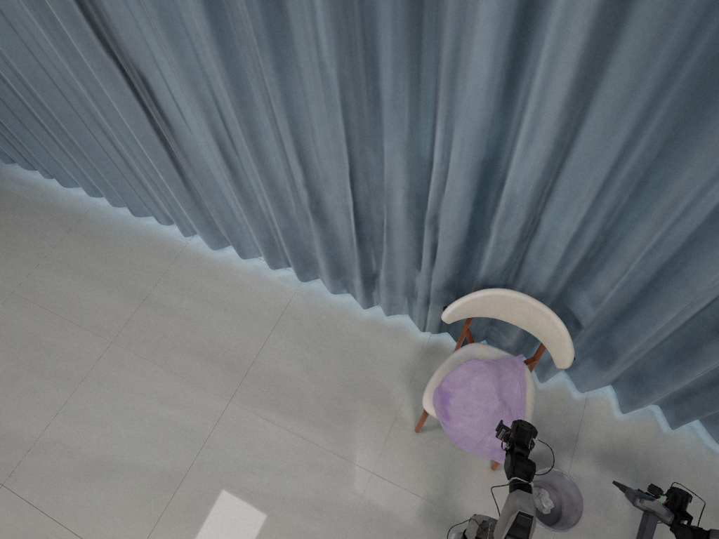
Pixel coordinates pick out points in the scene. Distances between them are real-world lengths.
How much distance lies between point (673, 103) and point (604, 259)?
579mm

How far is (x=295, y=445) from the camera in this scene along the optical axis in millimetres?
2243

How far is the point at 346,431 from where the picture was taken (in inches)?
88.82

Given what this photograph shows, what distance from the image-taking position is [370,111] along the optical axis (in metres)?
1.34

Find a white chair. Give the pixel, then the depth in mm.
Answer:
[562,347], 1634 mm

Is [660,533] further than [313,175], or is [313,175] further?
[660,533]

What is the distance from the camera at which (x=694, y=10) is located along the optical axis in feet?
2.65

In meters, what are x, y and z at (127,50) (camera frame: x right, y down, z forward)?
(-0.807, -0.761, 1.622)

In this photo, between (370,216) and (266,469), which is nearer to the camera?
(370,216)

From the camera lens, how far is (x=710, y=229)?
121.0cm

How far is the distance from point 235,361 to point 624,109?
209.7 cm

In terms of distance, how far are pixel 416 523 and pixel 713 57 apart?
1.94 meters

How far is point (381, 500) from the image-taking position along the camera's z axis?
209.3 centimetres

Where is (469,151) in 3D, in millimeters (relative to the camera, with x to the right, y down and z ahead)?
(310, -332, 1317)

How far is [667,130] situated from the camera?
1073 mm

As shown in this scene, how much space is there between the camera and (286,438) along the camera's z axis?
2261 mm

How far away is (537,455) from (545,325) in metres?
0.81

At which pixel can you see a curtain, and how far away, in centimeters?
[425, 58], 112.4 centimeters
